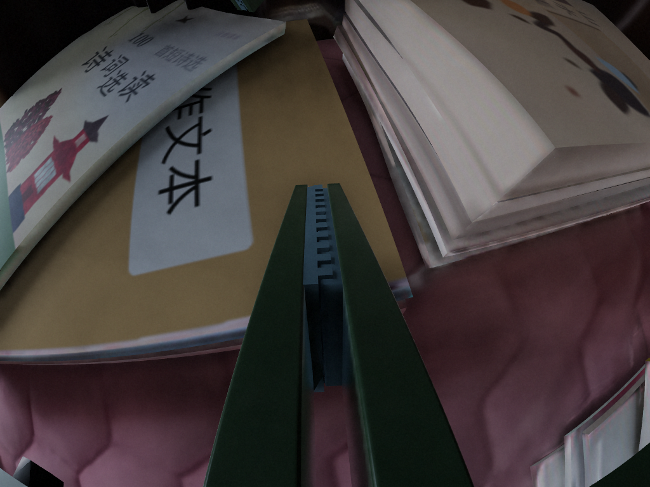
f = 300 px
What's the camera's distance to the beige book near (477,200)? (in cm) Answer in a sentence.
The range from the camera to the beige book near (477,200) is 8.1 cm.
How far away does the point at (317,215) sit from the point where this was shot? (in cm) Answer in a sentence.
The z-distance from the camera to the point at (317,215) is 6.0 cm.
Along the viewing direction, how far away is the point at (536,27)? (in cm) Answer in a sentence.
The camera depth at the point at (536,27) is 7.9 cm.
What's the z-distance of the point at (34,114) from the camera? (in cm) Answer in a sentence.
From where the picture was taken, the point at (34,114) is about 13.5 cm away.
